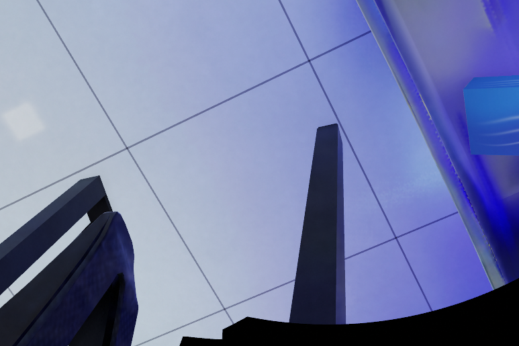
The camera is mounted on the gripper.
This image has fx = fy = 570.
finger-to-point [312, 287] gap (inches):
18
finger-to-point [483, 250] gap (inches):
16
